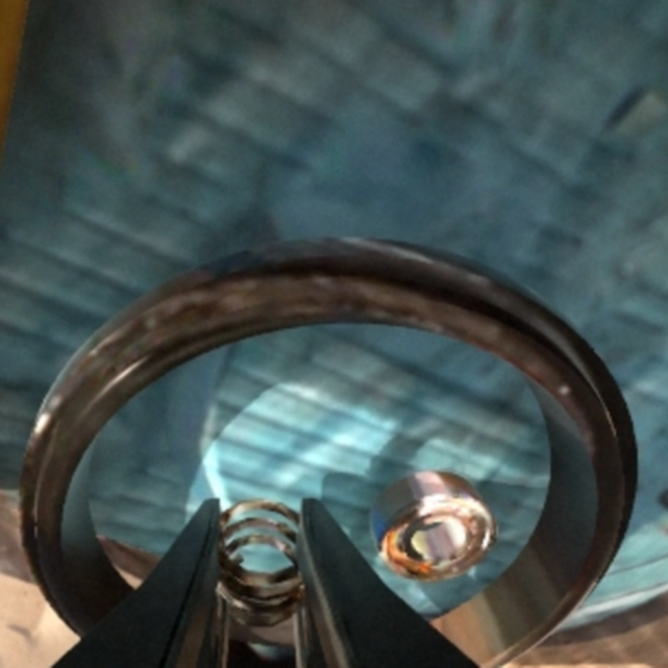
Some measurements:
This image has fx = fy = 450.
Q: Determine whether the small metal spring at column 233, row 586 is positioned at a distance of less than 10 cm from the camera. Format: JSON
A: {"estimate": true}
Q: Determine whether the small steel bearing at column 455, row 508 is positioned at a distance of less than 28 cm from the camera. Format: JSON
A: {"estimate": true}
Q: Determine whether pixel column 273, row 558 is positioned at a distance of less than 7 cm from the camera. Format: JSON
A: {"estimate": false}
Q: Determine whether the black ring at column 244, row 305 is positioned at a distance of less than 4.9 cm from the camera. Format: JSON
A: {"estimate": false}
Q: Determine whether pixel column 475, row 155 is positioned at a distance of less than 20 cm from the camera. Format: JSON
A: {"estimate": true}
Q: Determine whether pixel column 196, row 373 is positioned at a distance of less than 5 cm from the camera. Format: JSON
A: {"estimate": false}
